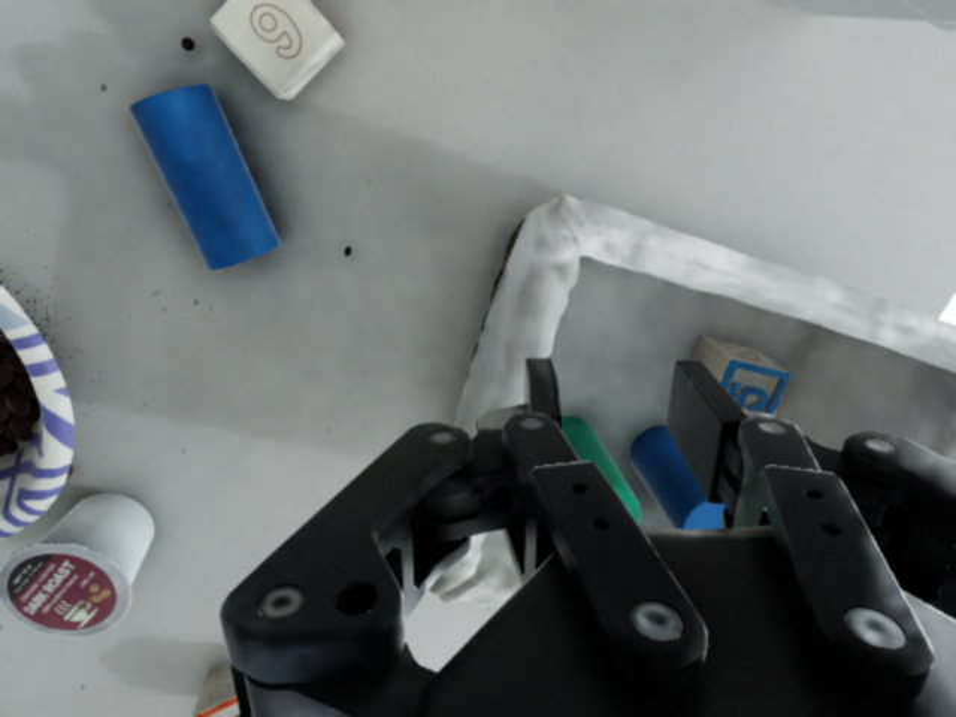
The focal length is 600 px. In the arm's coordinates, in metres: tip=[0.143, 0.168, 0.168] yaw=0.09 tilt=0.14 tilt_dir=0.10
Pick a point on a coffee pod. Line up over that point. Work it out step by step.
Coffee pod: pixel (82, 554)
Spot straight below the gripper: (539, 299)
Offset right in the picture ≈ -0.190 m
Offset up in the picture ≈ -0.090 m
Picture right, in the arm's axes = (cos(yaw), sin(yaw)) = (cos(0.09), sin(0.09)) = (0.996, 0.090)
Picture up, in the arm's axes = (-sin(yaw), cos(yaw)) = (-0.090, 0.996)
Move = offset right × picture right + offset up × picture up = -0.190 × (0.996, 0.090) + (-0.090) × (-0.090, 0.996) = (-0.181, -0.107) m
New position = tip + move = (0.143, 0.168) + (-0.181, -0.107) = (-0.038, 0.061) m
Length of the move = √((-0.181)² + (-0.107)²) = 0.210 m
Lined up before moving (within 0.02 m)? 0.210 ≥ 0.02, so no
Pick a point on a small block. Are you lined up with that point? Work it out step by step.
Small block: pixel (298, 30)
Spot straight below the gripper: (539, 299)
Offset right in the picture ≈ -0.087 m
Offset up in the picture ≈ 0.099 m
Picture right, in the arm's axes = (cos(yaw), sin(yaw)) = (cos(0.09), sin(0.09)) = (0.996, 0.090)
Picture up, in the arm's axes = (-sin(yaw), cos(yaw)) = (-0.090, 0.996)
Move = offset right × picture right + offset up × picture up = -0.087 × (0.996, 0.090) + 0.099 × (-0.090, 0.996) = (-0.096, 0.091) m
New position = tip + move = (0.143, 0.168) + (-0.096, 0.091) = (0.047, 0.259) m
Length of the move = √((-0.096)² + 0.091²) = 0.132 m
Lined up (within 0.02 m)? 0.132 ≥ 0.02, so no
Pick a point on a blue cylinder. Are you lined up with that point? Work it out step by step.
Blue cylinder: pixel (221, 211)
Spot straight below the gripper: (539, 299)
Offset right in the picture ≈ -0.121 m
Offset up in the picture ≈ 0.042 m
Picture right, in the arm's axes = (cos(yaw), sin(yaw)) = (cos(0.09), sin(0.09)) = (0.996, 0.090)
Picture up, in the arm's axes = (-sin(yaw), cos(yaw)) = (-0.090, 0.996)
Move = offset right × picture right + offset up × picture up = -0.121 × (0.996, 0.090) + 0.042 × (-0.090, 0.996) = (-0.124, 0.031) m
New position = tip + move = (0.143, 0.168) + (-0.124, 0.031) = (0.019, 0.199) m
Length of the move = √((-0.124)² + 0.031²) = 0.128 m
Lined up (within 0.02 m)? 0.128 ≥ 0.02, so no
